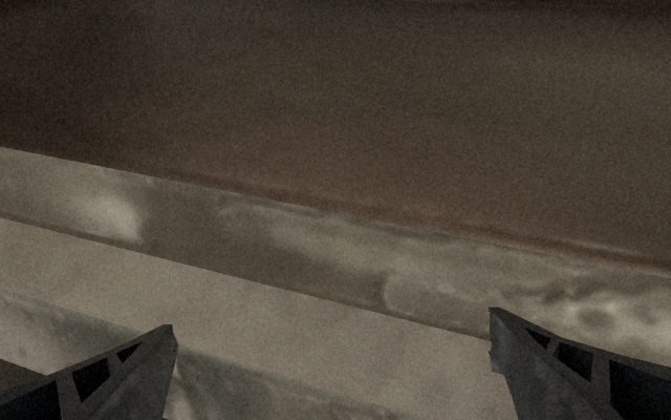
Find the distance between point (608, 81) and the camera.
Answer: Approx. 255 millimetres.
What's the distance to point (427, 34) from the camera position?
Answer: Approx. 319 millimetres.
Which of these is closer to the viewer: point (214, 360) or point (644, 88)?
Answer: Point (214, 360).
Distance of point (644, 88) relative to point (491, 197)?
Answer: Approx. 97 millimetres.
